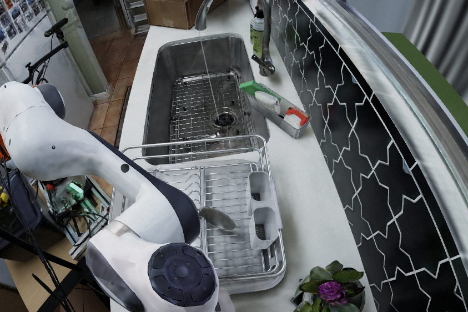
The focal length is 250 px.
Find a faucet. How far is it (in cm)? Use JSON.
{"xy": [206, 3], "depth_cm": 69.6}
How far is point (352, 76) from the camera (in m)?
0.484
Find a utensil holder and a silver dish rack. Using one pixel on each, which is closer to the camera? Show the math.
Utensil holder: at (264, 191), depth ≈ 57.1 cm
Silver dish rack: at (261, 154), depth ≈ 62.9 cm
Comparison: 57.1 < 62.9
Answer: utensil holder
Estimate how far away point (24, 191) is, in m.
0.620
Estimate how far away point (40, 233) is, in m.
0.596
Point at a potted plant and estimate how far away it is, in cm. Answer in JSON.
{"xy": [330, 306], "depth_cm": 34.6}
